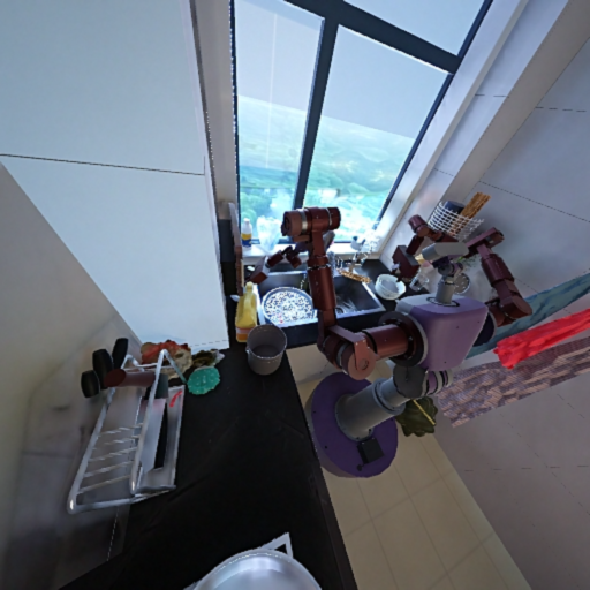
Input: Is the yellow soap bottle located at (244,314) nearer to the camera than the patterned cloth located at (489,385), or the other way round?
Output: That would be the yellow soap bottle.
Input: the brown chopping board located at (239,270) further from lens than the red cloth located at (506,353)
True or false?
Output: False
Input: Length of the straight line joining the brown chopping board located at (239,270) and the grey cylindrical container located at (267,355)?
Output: I'd say 389mm.
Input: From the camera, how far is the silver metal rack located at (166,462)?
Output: That's 541mm.
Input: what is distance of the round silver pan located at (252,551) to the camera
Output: About 390mm from the camera.
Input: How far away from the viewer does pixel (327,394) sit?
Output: Somewhere near 1247mm.
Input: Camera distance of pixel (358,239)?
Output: 1419mm from the camera.
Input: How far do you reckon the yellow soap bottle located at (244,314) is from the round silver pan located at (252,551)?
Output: Best guess: 569mm.
